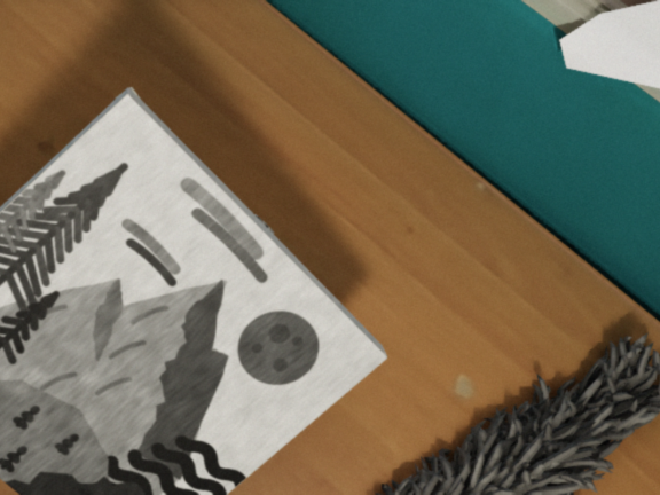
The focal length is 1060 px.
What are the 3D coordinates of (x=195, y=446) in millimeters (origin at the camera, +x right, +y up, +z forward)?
(-111, -164, 876)

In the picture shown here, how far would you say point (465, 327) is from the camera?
1086 mm

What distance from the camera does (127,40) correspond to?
3.826 ft

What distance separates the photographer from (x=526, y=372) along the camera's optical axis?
3.529ft

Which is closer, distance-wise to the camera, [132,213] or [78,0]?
[132,213]

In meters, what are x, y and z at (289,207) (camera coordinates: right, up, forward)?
(-0.043, 0.041, 1.111)

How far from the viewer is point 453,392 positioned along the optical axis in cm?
105.4

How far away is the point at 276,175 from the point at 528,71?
0.284 meters

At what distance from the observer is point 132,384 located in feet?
2.788

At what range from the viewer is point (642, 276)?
44.71 inches

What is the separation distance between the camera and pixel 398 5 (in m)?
1.088

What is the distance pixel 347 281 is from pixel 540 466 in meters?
0.270

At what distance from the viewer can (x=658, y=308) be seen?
1.156 metres

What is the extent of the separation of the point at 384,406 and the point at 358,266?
0.150m

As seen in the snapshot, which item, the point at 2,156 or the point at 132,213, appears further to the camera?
the point at 2,156

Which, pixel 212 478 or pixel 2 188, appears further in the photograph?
pixel 2 188

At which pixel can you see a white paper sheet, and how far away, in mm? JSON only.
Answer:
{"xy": [646, 39], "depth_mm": 885}

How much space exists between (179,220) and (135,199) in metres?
0.036
